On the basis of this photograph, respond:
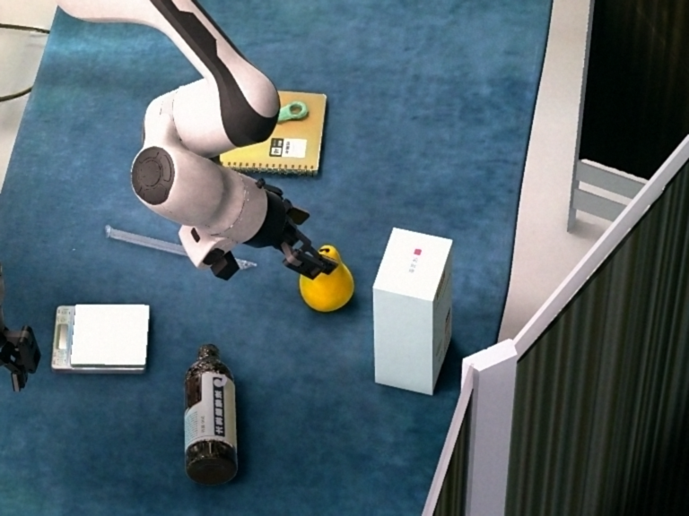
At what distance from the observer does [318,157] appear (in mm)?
3779

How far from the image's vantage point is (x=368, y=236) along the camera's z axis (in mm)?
3704

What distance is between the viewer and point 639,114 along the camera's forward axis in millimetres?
4371

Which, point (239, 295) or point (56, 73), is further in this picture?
point (56, 73)

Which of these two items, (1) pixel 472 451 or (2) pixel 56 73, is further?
(2) pixel 56 73

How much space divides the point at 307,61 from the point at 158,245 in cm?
40.5

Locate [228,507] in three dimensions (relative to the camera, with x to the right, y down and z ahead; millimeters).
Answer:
(-148, 318, 3429)

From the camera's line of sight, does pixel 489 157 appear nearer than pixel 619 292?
No

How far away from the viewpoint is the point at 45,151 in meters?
3.80

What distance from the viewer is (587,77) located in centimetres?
435.1

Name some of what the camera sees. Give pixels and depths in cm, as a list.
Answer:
- white cardboard box [418,285]: 338.6 cm
- digital scale [89,341]: 357.1 cm
- wrapped straw [163,247]: 368.2 cm
- dark brown bottle [217,397]: 345.7 cm

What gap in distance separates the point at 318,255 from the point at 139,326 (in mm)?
277

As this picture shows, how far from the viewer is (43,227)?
3713 millimetres

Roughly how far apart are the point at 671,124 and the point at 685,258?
174.3 cm

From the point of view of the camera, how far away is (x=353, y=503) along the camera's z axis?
3431mm

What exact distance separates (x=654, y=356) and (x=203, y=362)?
0.93 metres

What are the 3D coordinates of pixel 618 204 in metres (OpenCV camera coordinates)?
(0.462, -0.090, 4.547)

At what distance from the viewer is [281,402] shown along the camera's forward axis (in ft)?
11.58
